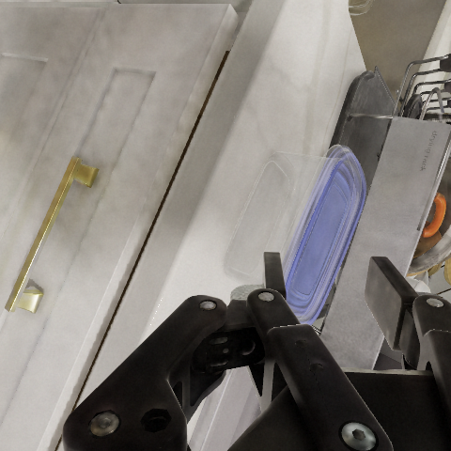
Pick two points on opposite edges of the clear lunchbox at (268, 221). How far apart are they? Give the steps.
Physical size ≈ 12.4 cm
Edge pixels: (238, 283), (301, 154)
Apparent size = sqrt((301 - 238)^2 + (283 - 154)^2) = 144 px
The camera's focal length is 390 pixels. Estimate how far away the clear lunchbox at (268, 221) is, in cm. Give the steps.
Depth = focal length * physical size / apparent size = 390 * 12.4 / 144 = 33.6 cm
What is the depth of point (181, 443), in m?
0.074
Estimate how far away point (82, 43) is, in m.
0.452
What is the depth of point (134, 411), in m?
0.078
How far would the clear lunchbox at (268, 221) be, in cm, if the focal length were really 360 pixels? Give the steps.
Depth = focal length * physical size / apparent size = 360 * 12.4 / 144 = 31.0 cm
